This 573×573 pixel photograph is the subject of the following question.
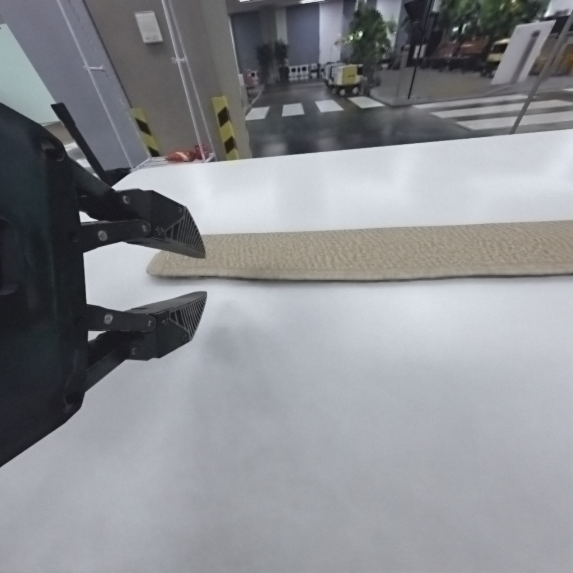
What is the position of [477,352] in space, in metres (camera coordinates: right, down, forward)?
(0.136, 0.047, 0.163)

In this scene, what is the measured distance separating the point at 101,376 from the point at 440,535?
0.544ft

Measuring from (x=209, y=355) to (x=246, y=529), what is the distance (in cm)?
10.3

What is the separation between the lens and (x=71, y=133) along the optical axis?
1.40m

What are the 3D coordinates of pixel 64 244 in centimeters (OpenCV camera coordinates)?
(-6.1, -1.2, 6.2)

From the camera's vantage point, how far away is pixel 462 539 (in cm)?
10.3

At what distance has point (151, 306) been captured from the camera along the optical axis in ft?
0.47

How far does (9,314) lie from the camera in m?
0.05

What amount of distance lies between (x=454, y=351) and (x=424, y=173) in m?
0.34

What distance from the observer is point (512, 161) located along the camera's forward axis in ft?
1.26

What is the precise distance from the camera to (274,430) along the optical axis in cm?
14.0

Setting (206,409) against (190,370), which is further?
(190,370)

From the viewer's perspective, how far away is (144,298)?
0.756 feet

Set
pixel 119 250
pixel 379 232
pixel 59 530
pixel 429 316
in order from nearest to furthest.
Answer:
1. pixel 59 530
2. pixel 429 316
3. pixel 379 232
4. pixel 119 250

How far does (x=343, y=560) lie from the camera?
10.2 centimetres

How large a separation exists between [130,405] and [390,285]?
23.0 cm

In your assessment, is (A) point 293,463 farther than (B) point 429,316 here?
No
